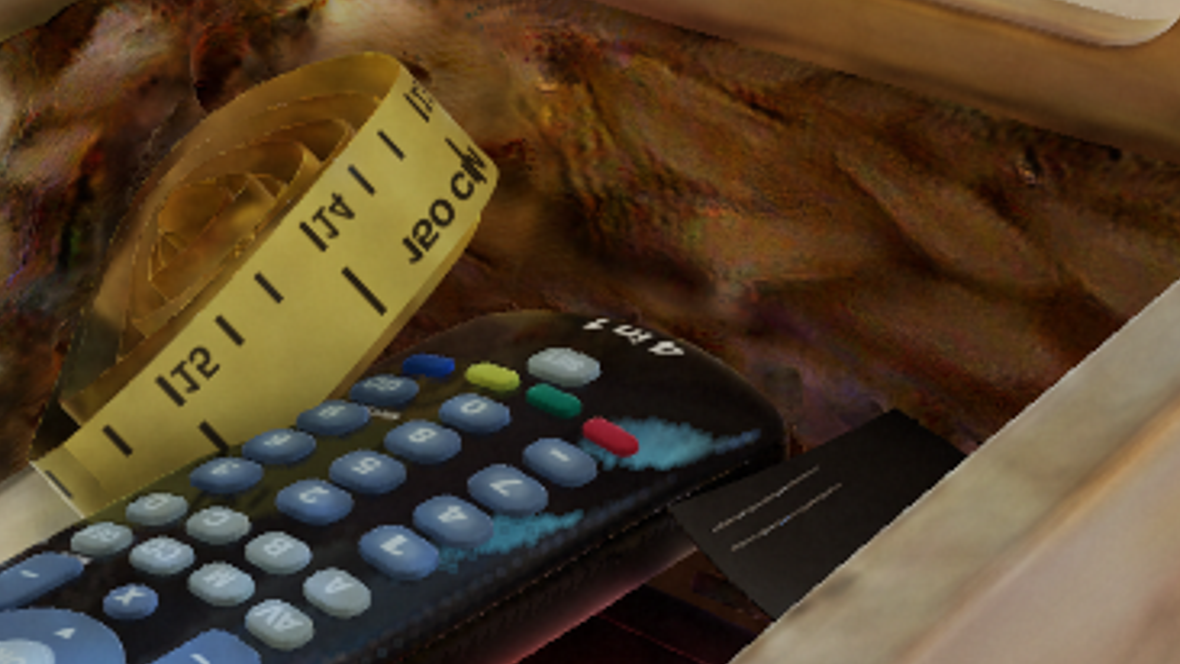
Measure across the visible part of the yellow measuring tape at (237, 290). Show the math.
Physical size: about 6.7 cm
Edges: (48, 480), (431, 97)
Size in pixels = sqrt((431 - 48)^2 + (480 - 97)^2) = 542 px
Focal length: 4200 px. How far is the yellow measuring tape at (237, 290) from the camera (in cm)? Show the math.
Distance = focal length * physical size / size in pixels = 4200 * 6.7 / 542 = 51.9 cm
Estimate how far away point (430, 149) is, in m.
0.512
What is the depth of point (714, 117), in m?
0.516
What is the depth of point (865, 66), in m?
0.505
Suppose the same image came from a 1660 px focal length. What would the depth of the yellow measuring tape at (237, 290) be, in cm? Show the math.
Distance = focal length * physical size / size in pixels = 1660 * 6.7 / 542 = 20.5 cm
